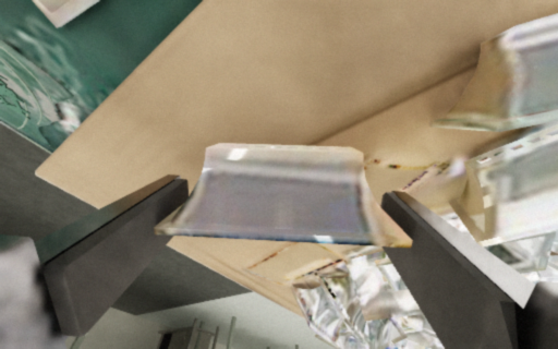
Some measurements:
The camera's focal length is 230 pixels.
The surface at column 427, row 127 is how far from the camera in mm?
It's roughly 79 mm from the lens.
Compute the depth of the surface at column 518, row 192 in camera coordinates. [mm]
Close to 72 mm.
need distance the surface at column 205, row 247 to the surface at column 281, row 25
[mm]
I'd say 132 mm.
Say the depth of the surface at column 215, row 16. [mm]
62 mm, roughly.
